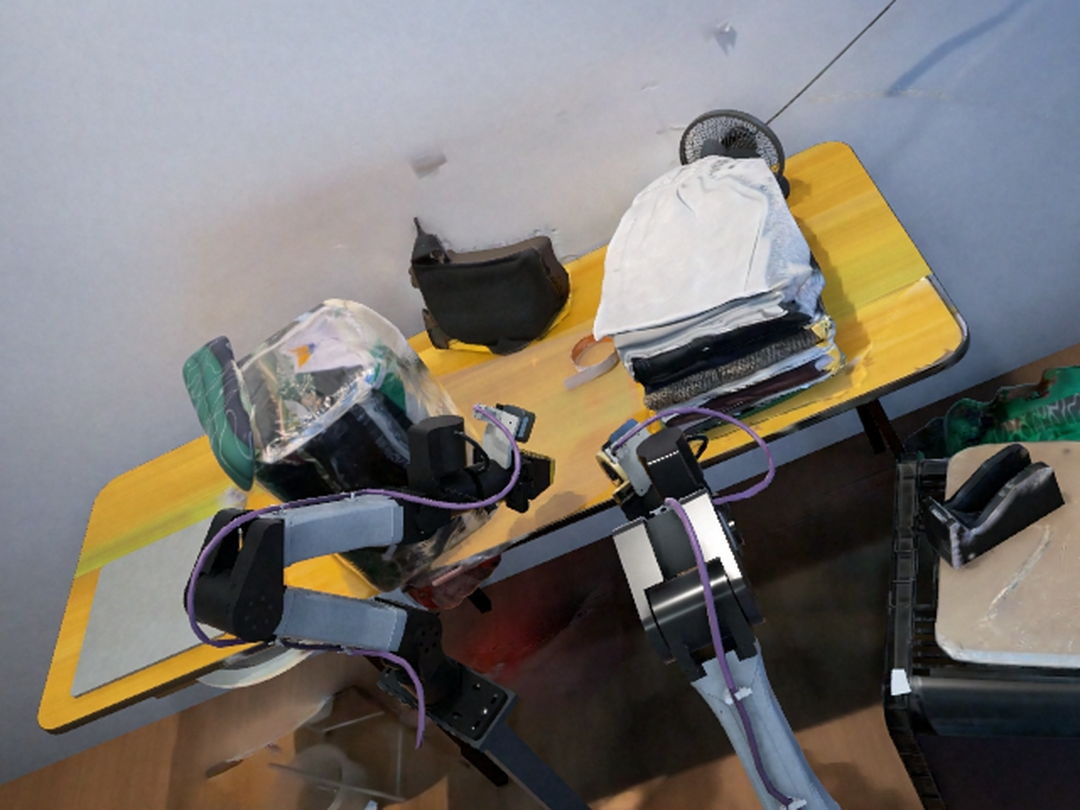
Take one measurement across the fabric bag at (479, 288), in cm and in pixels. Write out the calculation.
Real span: about 26.3 cm
Opposite edges: (412, 282), (568, 297)
Span in the image = sqrt((568 - 412)^2 + (297 - 282)^2) = 157 px
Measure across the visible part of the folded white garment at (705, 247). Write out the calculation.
Real span: about 26.6 cm
Opposite edges: (602, 281), (793, 219)
Span in the image = sqrt((793 - 602)^2 + (281 - 219)^2) = 201 px
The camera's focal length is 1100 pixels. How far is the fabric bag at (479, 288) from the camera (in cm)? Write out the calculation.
Depth = focal length * real span / span in the image = 1100 * 26.3 / 157 = 184.3 cm
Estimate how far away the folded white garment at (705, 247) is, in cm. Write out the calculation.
Depth = focal length * real span / span in the image = 1100 * 26.6 / 201 = 145.6 cm
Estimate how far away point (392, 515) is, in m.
1.274
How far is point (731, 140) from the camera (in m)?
1.667
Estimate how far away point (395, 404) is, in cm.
142.4
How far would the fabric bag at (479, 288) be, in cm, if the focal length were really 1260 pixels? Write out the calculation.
Depth = focal length * real span / span in the image = 1260 * 26.3 / 157 = 211.1 cm
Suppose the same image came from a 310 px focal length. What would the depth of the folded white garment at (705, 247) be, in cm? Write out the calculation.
Depth = focal length * real span / span in the image = 310 * 26.6 / 201 = 41.0 cm
